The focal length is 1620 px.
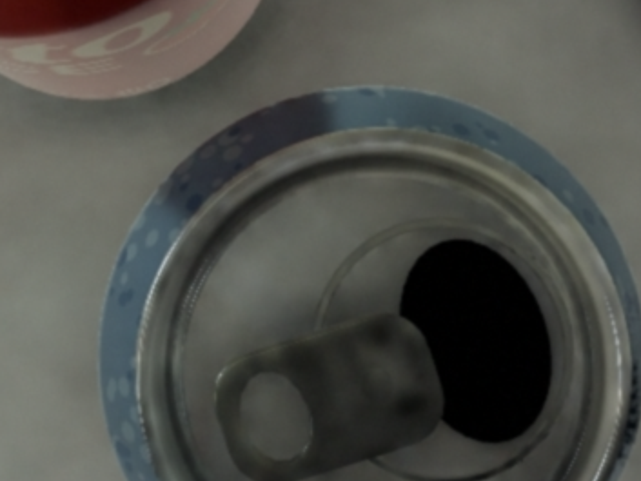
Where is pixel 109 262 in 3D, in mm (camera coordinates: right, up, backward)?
(-38, -4, -294)

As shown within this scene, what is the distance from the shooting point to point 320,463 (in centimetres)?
17.7

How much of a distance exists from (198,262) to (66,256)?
119mm

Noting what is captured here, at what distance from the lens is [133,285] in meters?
0.184

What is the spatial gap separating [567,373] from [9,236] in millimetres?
143

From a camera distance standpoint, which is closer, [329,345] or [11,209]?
[329,345]

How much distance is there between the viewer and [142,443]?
182mm

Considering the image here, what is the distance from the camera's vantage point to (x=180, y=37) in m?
0.234

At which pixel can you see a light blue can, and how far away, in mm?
[453, 396], 179 mm

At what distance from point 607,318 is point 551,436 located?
0.015 metres

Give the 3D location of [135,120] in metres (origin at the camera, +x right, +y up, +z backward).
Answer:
(-0.034, 0.022, -0.294)

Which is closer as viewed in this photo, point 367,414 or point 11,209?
point 367,414

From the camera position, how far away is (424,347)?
17.7 cm

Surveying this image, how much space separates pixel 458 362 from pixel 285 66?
0.126 meters

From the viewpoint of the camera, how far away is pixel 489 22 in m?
0.296

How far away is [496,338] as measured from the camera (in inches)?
7.03

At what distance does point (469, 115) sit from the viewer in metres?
0.188
